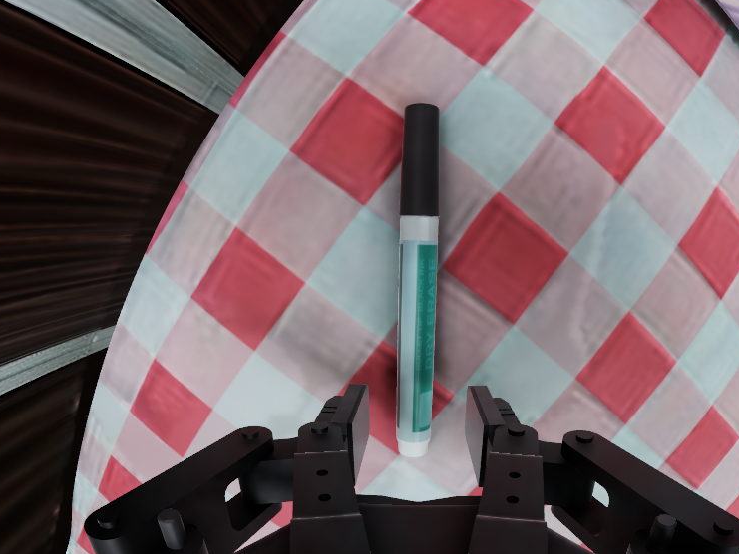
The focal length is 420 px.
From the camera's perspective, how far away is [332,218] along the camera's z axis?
0.176 metres

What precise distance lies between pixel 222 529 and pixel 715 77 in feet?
0.897

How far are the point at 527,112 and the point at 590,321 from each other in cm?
9.6

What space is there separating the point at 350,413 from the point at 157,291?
12.3 cm

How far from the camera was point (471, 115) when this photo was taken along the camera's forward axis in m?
0.164

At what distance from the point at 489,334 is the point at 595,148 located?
95 mm

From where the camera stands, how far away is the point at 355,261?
0.176 metres

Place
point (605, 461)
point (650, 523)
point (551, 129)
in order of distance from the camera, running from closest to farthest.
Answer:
point (650, 523) → point (605, 461) → point (551, 129)

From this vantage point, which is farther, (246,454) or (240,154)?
(240,154)

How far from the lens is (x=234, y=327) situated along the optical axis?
0.186m

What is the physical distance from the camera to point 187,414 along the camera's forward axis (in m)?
0.194

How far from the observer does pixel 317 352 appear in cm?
18.2

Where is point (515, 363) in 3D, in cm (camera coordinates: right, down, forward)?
(6.3, 3.7, 17.3)

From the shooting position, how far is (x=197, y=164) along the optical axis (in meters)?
0.180

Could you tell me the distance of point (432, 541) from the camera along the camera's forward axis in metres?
0.064

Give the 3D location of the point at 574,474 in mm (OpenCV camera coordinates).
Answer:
(53, 51, 92)

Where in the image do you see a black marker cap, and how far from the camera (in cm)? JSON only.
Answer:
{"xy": [424, 186], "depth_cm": 15.4}

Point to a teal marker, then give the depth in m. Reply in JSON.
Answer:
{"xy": [413, 342], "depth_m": 0.161}

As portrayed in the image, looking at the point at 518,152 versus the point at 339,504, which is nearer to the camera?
the point at 339,504
